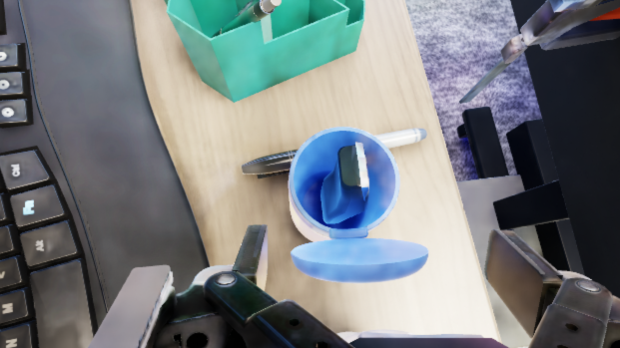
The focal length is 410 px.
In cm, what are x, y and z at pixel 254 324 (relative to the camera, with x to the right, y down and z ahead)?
(-1.2, 3.3, 9.0)

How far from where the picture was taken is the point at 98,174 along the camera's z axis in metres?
0.262

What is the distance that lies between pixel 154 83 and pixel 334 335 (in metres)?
0.274

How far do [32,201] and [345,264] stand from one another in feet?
0.685

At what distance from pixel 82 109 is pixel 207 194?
9.9 centimetres

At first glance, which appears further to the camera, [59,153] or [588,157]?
[588,157]

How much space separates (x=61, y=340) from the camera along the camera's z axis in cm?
22.8

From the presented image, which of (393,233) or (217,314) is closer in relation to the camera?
(217,314)

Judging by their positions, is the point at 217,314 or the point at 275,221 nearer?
the point at 217,314

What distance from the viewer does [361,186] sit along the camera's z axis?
0.683 ft

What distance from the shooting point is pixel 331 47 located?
11.61 inches

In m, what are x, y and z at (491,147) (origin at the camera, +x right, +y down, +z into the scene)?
(0.451, -0.067, 1.009)

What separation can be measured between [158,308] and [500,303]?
3.182 ft

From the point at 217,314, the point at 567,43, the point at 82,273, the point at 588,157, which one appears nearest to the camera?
the point at 217,314

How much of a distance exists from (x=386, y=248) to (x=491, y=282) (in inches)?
1.60

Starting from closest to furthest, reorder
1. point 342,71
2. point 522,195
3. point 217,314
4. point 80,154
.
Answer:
1. point 217,314
2. point 80,154
3. point 342,71
4. point 522,195

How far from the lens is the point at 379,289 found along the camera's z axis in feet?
0.914

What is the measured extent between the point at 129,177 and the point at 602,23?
44.9 centimetres

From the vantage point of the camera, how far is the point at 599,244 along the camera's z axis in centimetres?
46.9

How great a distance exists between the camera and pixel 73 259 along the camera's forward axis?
0.245 meters

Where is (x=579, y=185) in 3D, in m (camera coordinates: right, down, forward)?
(0.326, 0.015, 0.491)

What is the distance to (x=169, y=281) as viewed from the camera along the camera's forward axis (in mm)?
108

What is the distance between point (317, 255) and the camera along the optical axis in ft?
0.510
